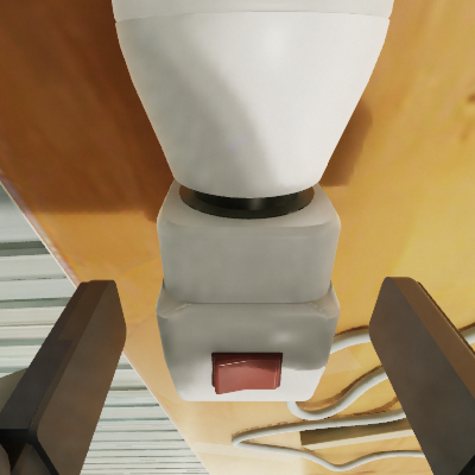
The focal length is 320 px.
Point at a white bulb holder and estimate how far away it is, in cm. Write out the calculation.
Pixel: (249, 293)
Edge pixels: (160, 290), (334, 292)
Apparent size = √((334 − 160)² + (292 − 290)²) = 174 px
Physical size ≈ 3.8 cm
Distance from the camera = focal length × physical size / apparent size = 320 × 3.8 / 174 = 7.0 cm
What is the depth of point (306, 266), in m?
0.063
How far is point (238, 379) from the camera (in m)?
0.074
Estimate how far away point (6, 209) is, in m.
0.135
